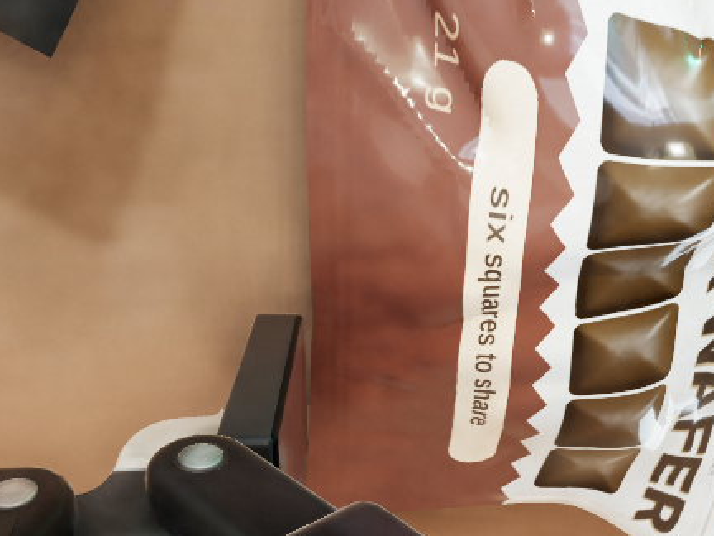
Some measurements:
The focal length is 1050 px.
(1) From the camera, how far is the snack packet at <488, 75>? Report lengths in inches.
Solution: About 5.4 in.
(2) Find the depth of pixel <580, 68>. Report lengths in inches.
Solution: About 5.2 in.
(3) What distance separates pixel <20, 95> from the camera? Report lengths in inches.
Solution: About 5.6 in.
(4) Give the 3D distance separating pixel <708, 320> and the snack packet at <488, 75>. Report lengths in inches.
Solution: About 1.7 in.
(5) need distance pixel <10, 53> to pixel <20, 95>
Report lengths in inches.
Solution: About 0.2 in.
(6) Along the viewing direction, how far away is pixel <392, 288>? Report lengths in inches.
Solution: About 5.7 in.
